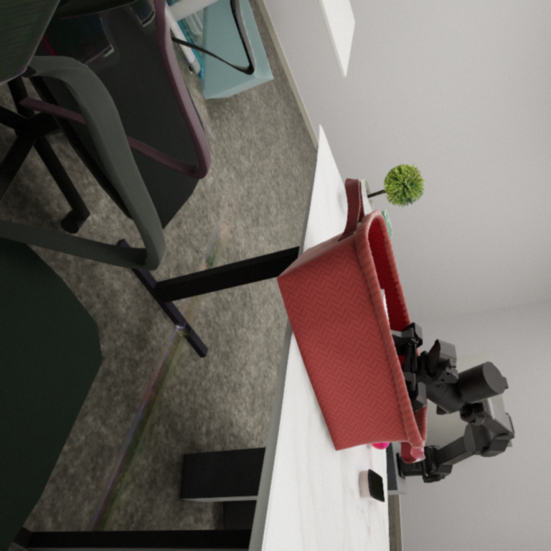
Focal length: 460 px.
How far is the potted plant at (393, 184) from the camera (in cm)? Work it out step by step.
True size ≈ 10.0 cm
Opposite edges: (391, 169), (396, 204)
Size in the image = √((396 − 391)² + (204 − 169)²) = 35 px
Depth = focal length × true size / size in the image = 460 × 10.0 / 35 = 131.4 cm
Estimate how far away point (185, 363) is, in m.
1.711
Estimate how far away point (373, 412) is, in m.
0.767
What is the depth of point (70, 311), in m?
0.727
